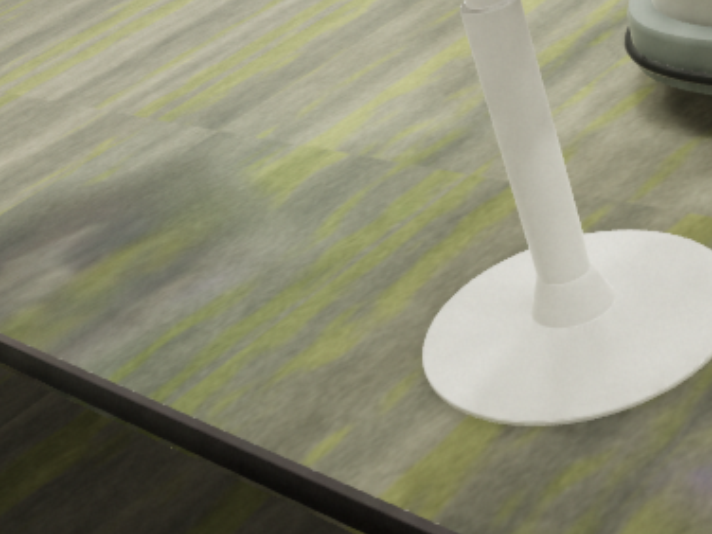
Question: I'd like the distance from the camera to pixel (553, 188).
(1) 162cm (2) 112cm (3) 77cm (4) 53cm
Answer: (2) 112cm

Question: If you stretched a string from pixel (269, 400) straight to pixel (368, 4), how long would it be?
(1) 28cm (2) 109cm (3) 214cm (4) 55cm
Answer: (2) 109cm

Question: At what distance from the camera does pixel (385, 72) appear?
(1) 107cm (2) 190cm
Answer: (2) 190cm

Question: Pixel (218, 203) is how far from pixel (209, 40)?
(1) 96cm (2) 67cm
Answer: (2) 67cm

